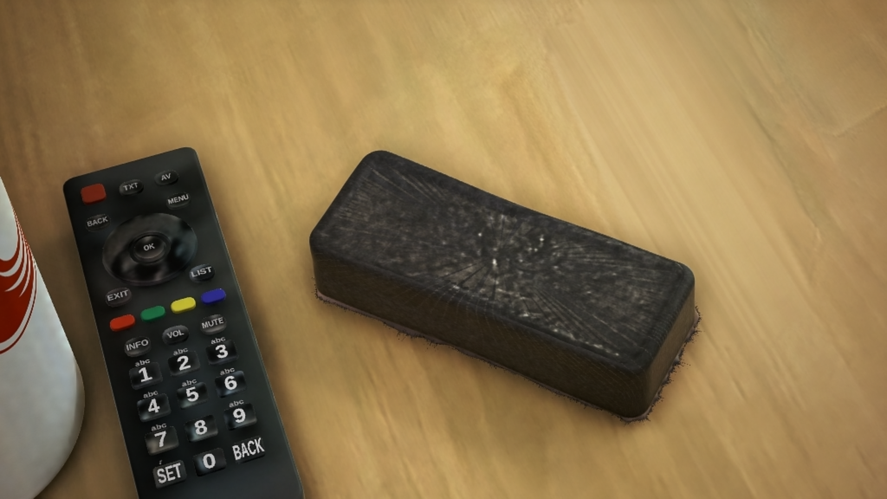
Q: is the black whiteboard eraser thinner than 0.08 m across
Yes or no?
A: Yes
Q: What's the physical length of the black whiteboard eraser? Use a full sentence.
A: Judging from the image, the black whiteboard eraser is about 0.130 m long.
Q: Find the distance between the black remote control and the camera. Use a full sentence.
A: The range from the camera to the black remote control is 0.551 m.
